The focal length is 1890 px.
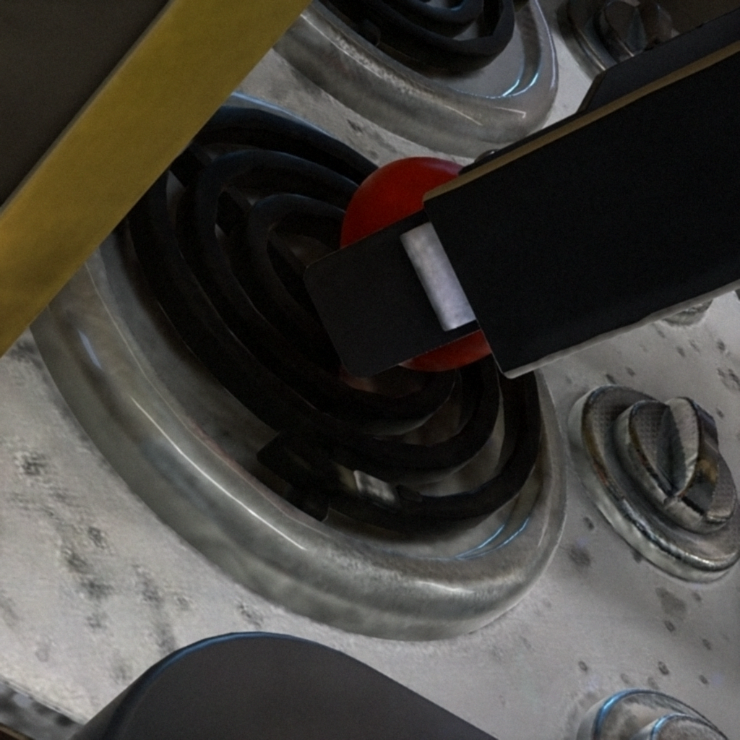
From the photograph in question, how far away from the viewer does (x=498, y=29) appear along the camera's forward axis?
50.6 cm

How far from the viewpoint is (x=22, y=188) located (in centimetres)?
22.7

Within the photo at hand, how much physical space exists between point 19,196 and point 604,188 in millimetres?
85

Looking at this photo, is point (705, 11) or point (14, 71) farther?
point (705, 11)

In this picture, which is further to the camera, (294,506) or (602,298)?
(294,506)

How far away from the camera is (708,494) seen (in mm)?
429

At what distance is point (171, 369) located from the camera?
0.349 meters

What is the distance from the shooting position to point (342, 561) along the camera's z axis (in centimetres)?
34.0

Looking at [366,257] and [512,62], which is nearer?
[366,257]

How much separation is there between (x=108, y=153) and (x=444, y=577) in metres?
0.154

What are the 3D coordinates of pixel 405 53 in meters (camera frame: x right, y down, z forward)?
(0.009, -0.080, 0.476)

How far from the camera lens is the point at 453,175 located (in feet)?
1.185

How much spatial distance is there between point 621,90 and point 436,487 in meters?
0.110

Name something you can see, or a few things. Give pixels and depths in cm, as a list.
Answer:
- hob knob (703, 500): 42.9 cm

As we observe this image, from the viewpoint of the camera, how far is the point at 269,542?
13.13 inches

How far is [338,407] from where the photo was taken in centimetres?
36.0

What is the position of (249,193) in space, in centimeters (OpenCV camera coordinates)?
(-2.6, -3.8, 40.2)

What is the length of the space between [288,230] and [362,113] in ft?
0.275
